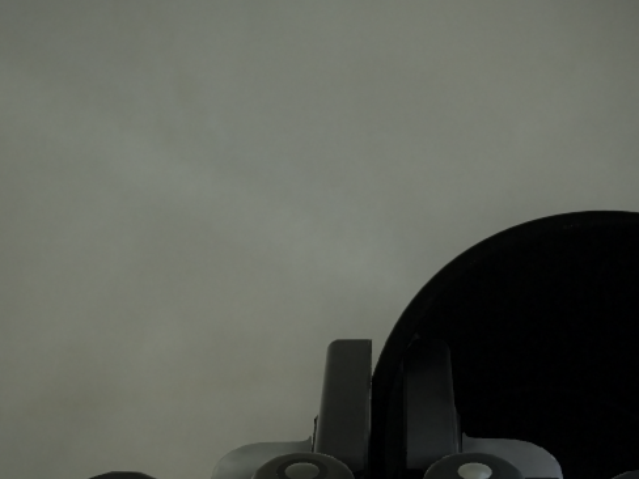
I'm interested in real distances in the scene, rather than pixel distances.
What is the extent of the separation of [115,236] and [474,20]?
12.0 cm

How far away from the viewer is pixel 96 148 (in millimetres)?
279

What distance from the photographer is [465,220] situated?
0.272 m

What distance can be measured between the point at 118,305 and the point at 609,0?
169 millimetres

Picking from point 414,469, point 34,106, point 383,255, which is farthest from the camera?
point 34,106

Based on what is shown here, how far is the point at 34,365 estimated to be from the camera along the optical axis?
0.244 meters

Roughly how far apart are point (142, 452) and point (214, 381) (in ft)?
0.071

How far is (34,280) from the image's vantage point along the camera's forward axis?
256 mm

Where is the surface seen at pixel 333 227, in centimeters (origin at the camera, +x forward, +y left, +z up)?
(26.8, -0.3, 0.3)

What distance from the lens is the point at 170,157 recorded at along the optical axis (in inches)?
10.95

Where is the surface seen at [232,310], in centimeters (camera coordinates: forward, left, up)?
(25.4, 2.0, -1.6)

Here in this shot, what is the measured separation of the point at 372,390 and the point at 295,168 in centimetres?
13.1

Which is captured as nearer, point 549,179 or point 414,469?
point 414,469

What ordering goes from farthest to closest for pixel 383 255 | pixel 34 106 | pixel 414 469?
pixel 34 106 > pixel 383 255 > pixel 414 469

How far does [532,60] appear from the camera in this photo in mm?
304

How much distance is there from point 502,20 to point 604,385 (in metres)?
0.134

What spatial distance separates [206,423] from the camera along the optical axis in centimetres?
23.8

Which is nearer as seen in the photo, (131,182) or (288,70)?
(131,182)

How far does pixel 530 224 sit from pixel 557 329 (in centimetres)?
3.8

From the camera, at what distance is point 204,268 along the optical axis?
0.260m

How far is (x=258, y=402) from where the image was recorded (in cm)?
24.1

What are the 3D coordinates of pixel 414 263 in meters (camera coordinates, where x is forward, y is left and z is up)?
(0.263, -0.023, -0.006)
